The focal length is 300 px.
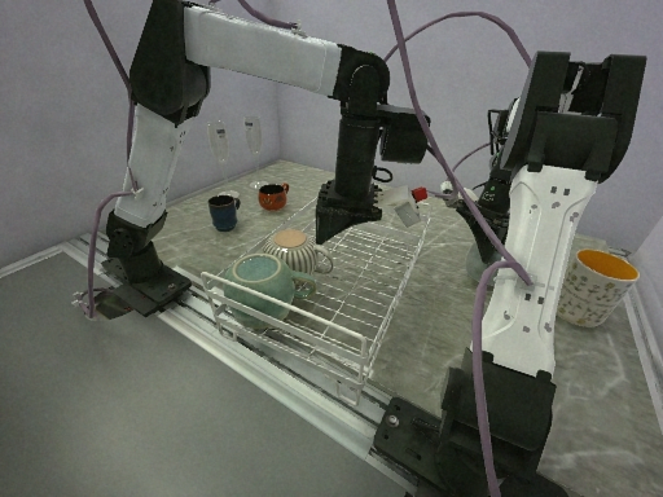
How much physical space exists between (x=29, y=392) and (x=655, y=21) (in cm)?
125.8

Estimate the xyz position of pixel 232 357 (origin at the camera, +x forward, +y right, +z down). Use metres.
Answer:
(0.468, -0.156, 0.172)

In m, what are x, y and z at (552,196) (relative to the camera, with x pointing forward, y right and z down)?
(0.279, 0.207, -0.049)

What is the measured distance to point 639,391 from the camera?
0.446 m

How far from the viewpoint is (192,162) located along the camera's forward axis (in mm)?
931

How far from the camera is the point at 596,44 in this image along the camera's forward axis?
2.112 ft

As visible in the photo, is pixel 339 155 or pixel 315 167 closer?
pixel 339 155

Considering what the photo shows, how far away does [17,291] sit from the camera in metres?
0.573

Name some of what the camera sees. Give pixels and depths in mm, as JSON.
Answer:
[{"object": "white wire dish rack", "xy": [238, 306], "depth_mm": 416}, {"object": "white patterned tall cup", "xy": [585, 299], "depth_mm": 514}, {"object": "small dark blue cup", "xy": [224, 223], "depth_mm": 752}, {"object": "clear stemmed glass", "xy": [220, 154], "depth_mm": 856}, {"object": "red-orange cup", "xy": [272, 192], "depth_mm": 908}]

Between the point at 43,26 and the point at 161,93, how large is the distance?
468 mm

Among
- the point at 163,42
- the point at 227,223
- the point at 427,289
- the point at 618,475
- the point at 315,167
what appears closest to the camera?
the point at 163,42

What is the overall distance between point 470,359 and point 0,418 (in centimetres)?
58.7

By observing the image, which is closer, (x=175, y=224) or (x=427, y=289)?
(x=427, y=289)

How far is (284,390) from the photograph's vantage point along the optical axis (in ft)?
1.402

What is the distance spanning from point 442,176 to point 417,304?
53.1 cm

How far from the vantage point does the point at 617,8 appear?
606mm

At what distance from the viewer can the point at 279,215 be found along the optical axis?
858 mm

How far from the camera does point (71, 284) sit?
59.4 cm
